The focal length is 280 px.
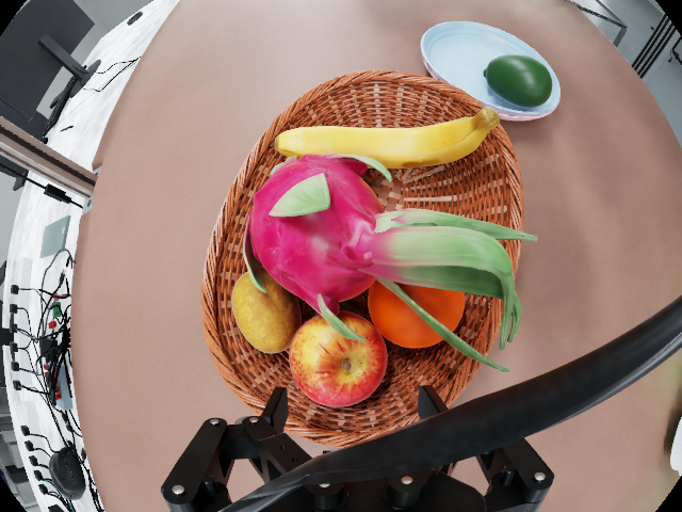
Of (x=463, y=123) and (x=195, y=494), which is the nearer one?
(x=195, y=494)

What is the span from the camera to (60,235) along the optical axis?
38.5 centimetres

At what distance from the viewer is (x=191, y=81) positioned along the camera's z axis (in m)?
0.396

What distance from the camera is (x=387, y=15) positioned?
0.357m

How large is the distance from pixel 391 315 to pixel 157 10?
1385 millimetres

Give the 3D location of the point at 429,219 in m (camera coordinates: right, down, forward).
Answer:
(0.048, -0.020, 0.145)

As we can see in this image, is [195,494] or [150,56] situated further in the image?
[150,56]

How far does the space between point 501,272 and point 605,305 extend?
0.256 m

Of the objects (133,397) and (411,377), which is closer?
(411,377)

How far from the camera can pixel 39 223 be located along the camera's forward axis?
443 mm

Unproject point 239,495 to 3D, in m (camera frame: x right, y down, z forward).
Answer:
(-0.120, 0.282, 0.228)

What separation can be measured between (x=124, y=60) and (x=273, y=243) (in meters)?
0.981

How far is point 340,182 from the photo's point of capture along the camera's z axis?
0.556 ft

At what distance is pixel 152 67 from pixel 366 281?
721 millimetres

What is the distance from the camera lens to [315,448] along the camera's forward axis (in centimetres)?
23.3

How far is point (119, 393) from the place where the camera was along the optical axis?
0.282 m

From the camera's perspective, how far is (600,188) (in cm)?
23.7
